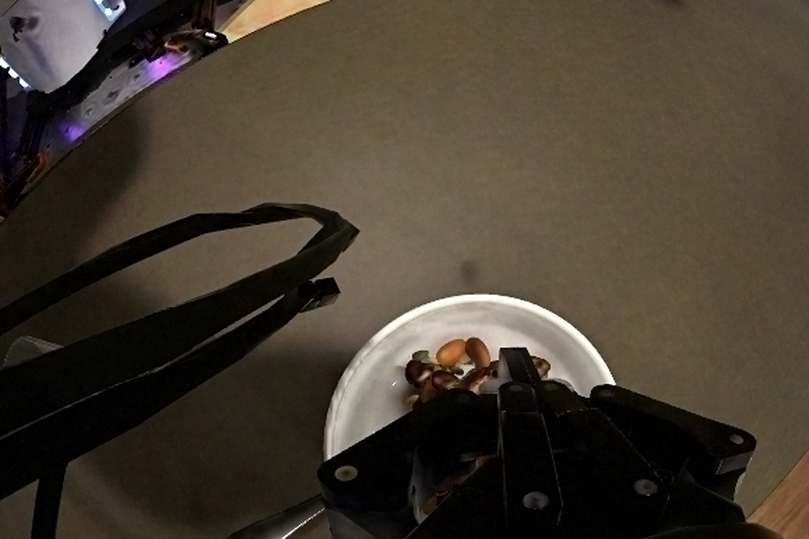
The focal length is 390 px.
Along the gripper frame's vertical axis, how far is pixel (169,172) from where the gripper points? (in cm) up 11.1cm
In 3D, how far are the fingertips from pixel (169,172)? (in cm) roughly 30.3cm
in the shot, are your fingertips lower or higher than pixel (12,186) lower
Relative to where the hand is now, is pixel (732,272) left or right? right
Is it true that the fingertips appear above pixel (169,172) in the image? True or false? false
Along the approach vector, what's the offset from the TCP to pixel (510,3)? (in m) roughly 0.221m
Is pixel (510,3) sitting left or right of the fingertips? right
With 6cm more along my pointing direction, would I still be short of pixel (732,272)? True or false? true
